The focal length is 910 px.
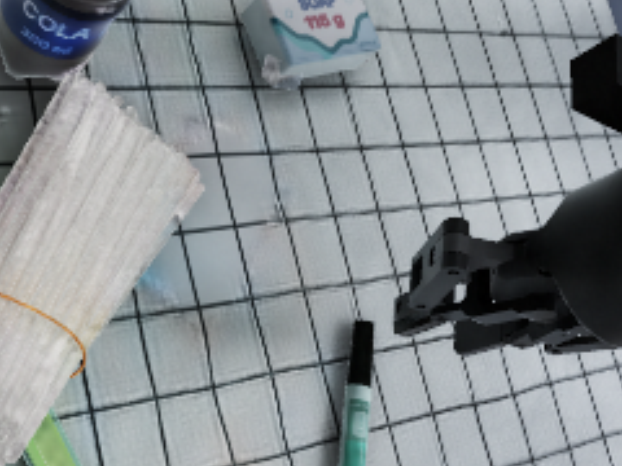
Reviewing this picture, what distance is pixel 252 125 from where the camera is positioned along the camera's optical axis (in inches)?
23.13

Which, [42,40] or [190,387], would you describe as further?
[190,387]

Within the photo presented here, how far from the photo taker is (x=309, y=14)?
23.40 inches

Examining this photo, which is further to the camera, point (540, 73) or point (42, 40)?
point (540, 73)

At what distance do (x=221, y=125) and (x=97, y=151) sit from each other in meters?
0.12

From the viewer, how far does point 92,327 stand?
0.43 metres

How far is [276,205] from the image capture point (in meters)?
0.58

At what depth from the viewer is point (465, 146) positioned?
0.68m

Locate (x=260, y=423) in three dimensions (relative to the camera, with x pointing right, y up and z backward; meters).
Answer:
(-0.029, -0.110, -0.527)

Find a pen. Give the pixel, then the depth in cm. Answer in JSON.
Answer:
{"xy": [348, 449], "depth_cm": 53.5}

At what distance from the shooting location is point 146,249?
1.526ft

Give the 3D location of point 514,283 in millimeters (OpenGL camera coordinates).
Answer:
(90, -22, -404)

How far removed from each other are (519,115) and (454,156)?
87mm

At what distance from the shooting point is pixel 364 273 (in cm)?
59.9

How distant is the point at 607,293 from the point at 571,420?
0.32 m

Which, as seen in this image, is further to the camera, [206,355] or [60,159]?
[206,355]

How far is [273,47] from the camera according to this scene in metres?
0.58

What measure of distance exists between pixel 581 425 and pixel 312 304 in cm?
23.3
